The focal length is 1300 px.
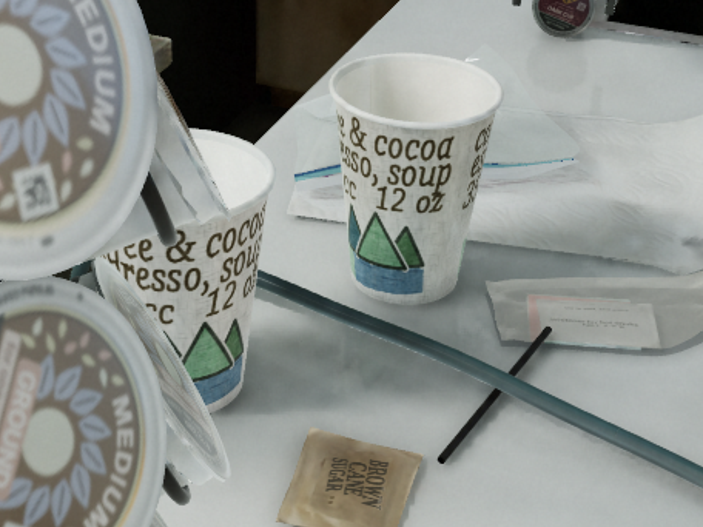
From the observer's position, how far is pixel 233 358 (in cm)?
60.1

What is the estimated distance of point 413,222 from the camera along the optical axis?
0.66 metres

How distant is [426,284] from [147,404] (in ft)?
1.59

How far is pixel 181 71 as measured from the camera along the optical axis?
254.3 cm

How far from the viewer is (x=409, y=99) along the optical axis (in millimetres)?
705

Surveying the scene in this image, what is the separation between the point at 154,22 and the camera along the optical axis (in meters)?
2.40

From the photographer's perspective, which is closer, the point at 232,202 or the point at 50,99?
the point at 50,99

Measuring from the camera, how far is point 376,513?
1.803 feet

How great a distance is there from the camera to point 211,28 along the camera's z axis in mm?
2634

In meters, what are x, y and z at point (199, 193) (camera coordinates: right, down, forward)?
(-0.025, -0.011, 0.211)

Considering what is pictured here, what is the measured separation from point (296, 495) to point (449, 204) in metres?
0.18

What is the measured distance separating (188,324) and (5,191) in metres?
0.42

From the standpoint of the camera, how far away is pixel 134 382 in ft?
0.68

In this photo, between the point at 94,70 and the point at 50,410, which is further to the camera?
the point at 50,410

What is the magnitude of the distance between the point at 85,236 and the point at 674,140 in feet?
2.43

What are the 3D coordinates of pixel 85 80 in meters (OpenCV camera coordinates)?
(-0.034, -0.023, 0.167)

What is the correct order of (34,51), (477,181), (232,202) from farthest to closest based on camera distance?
1. (477,181)
2. (232,202)
3. (34,51)
